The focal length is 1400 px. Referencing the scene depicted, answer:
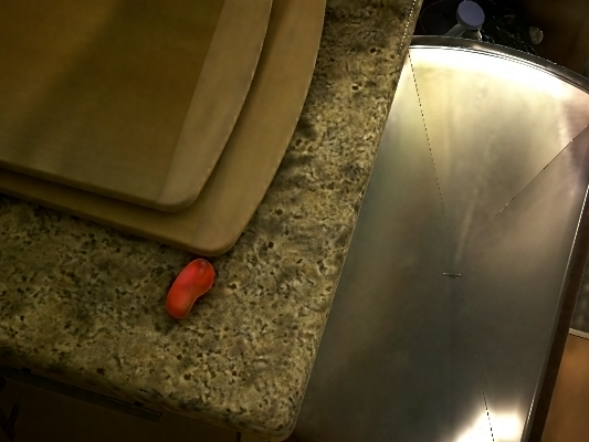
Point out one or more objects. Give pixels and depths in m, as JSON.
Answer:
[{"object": "wooden cutting board", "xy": [263, 104], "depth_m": 1.197}]

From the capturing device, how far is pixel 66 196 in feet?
3.790

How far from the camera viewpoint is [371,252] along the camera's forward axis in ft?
4.506

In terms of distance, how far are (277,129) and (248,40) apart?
83 millimetres

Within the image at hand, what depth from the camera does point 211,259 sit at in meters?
1.158

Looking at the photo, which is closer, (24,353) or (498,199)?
(24,353)

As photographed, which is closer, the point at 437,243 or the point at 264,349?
the point at 264,349

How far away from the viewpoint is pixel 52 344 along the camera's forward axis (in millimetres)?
1123

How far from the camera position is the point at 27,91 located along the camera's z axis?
1172mm

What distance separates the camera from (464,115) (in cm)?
143.7

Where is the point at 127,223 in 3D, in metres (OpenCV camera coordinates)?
(-0.137, 0.002, 1.149)

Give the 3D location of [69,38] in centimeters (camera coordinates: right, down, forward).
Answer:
(-19.3, -15.6, 119.4)

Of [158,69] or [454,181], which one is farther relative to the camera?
[454,181]

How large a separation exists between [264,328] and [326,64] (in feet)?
0.824

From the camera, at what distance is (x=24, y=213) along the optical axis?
1.164 m

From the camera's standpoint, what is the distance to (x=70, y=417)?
1.465m

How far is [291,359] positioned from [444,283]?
0.932 ft

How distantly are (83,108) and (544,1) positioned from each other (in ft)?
2.991
